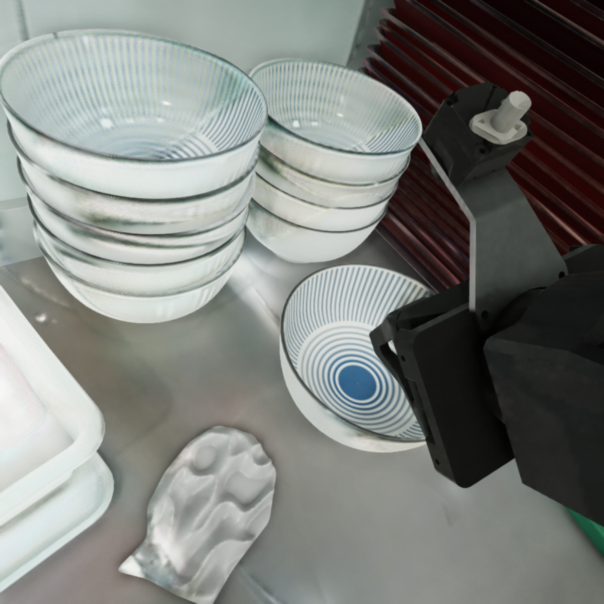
Q1. So how far away from us is the crumpled aluminium foil at (190,547) in this picture? [mm] Format: JSON
A1. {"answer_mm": 297}

Q2. Which of pixel (102,508) and pixel (274,82) is at the front, depth-wise? Format: JSON
A2. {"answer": "pixel (102,508)"}

Q3. Pixel (302,387): more than 100 mm from the lens or not? Format: JSON
A3. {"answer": true}

